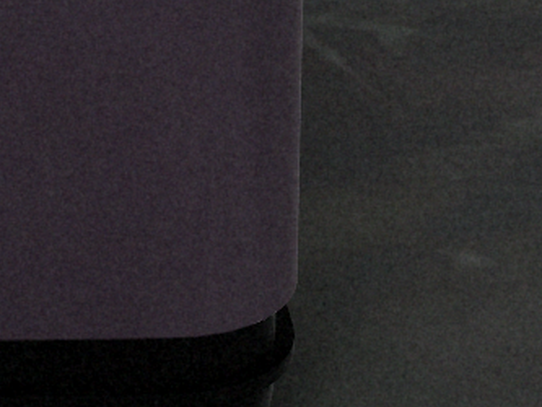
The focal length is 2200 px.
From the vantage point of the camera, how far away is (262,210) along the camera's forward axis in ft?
0.756

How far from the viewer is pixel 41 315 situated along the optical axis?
22.8cm

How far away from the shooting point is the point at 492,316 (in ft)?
0.929

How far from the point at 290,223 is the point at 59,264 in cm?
2.6

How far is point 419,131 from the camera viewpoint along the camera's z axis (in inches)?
13.42

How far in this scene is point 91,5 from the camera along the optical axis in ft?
0.709

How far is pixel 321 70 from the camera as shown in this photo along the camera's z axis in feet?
1.191

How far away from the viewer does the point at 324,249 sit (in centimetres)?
29.9

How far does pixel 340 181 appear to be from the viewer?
12.64 inches

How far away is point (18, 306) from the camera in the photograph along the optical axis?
8.95 inches

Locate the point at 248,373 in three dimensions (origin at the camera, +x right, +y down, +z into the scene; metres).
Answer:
(-0.002, 0.018, 0.238)

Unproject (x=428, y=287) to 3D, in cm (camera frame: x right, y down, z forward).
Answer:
(2.1, 1.1, 29.0)

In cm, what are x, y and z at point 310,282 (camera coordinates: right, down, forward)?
(0.5, 1.0, 29.0)

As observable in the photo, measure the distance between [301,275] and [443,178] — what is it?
41mm
